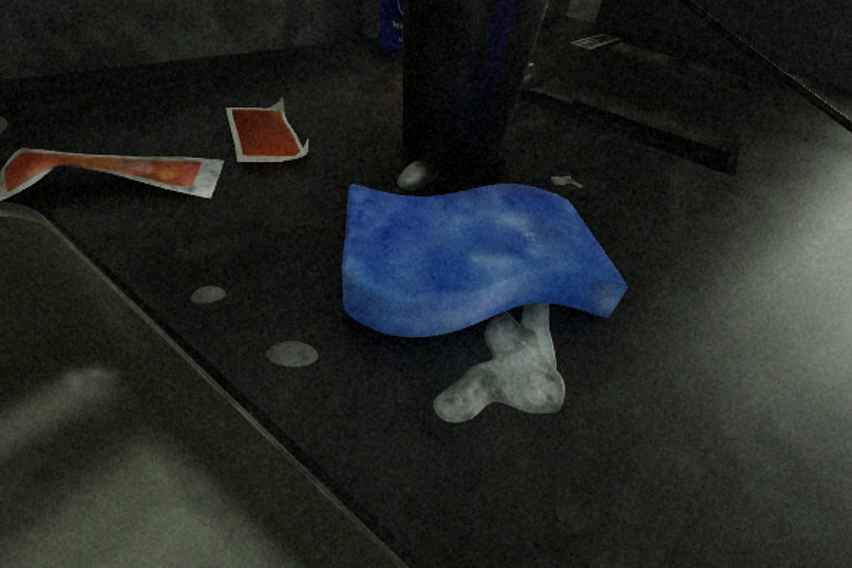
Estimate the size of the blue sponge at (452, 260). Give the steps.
Real span ~ 10.9 cm
Endpoints: (342, 260), (609, 260)
Span in pixels = 609 - 342 = 267 px
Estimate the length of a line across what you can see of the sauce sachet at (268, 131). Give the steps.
Real span ~ 3.8 cm
Endpoints: (234, 138), (292, 127)
Span in pixels = sqrt((292 - 234)**2 + (138 - 127)**2) = 59 px
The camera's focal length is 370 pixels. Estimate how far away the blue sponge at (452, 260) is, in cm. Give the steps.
Distance from the camera = focal length * real span / span in pixels = 370 * 10.9 / 267 = 15.1 cm
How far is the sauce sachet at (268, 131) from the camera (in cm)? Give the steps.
Distance from the camera = focal length * real span / span in pixels = 370 * 3.8 / 59 = 23.8 cm
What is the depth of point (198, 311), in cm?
13.4
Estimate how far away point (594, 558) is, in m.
0.10
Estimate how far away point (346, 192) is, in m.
0.20
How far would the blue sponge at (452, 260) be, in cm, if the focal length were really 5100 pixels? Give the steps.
Distance from the camera = focal length * real span / span in pixels = 5100 * 10.9 / 267 = 208.2 cm
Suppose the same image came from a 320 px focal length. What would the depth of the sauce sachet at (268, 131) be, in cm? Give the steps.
Distance from the camera = focal length * real span / span in pixels = 320 * 3.8 / 59 = 20.6 cm
